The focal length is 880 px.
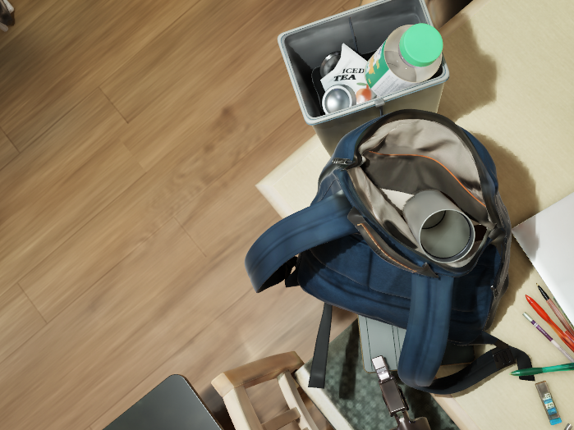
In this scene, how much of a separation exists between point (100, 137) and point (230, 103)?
1.293ft

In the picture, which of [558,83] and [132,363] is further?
[132,363]

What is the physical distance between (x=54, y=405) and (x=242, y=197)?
780mm

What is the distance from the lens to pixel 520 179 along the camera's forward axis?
1.589 meters

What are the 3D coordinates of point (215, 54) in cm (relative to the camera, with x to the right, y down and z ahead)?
(-20.7, -46.5, 254.8)

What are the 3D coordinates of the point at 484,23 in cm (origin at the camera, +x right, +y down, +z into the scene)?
(36.9, -35.8, 165.0)

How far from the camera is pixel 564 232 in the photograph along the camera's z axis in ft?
5.052

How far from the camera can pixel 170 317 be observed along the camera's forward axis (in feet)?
7.977

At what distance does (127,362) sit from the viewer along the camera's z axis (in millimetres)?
2428

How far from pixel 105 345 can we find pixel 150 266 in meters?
0.253

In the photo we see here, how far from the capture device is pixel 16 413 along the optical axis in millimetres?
2450

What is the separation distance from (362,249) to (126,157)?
1305mm

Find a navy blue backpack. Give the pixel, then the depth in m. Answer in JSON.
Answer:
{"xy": [366, 192], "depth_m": 1.304}

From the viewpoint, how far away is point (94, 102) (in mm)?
2580

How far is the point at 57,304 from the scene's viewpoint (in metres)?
2.488

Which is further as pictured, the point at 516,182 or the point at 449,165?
the point at 516,182

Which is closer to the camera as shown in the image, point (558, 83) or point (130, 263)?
point (558, 83)

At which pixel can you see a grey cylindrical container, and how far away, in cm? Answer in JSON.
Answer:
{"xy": [455, 240], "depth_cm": 131.4}

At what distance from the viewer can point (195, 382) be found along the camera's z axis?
238.9cm
